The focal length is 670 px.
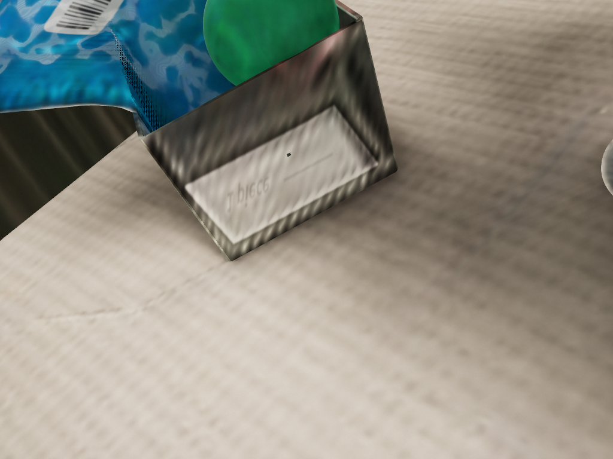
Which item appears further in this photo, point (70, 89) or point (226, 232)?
point (226, 232)

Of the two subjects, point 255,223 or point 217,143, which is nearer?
point 217,143

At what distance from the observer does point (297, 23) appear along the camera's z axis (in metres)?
0.276

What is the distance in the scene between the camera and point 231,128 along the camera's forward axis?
28.8 cm

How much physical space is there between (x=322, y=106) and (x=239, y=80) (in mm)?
39

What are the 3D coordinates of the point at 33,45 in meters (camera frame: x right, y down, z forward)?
(-0.127, -0.086, 0.310)

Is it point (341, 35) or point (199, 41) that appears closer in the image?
point (341, 35)

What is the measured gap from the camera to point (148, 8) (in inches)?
12.73

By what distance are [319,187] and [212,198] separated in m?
0.054

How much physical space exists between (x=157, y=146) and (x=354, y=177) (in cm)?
10.1

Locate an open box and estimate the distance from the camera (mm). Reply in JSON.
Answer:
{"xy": [317, 113], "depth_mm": 302}

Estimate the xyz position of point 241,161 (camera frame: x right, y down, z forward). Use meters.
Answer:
(-0.029, -0.031, 0.299)

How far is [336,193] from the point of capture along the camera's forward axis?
1.085 ft

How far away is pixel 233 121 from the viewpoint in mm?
286

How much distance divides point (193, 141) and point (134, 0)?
9.0cm

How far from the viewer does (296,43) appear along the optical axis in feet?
0.916

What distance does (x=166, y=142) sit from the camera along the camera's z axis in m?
0.278

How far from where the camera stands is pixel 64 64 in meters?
0.296
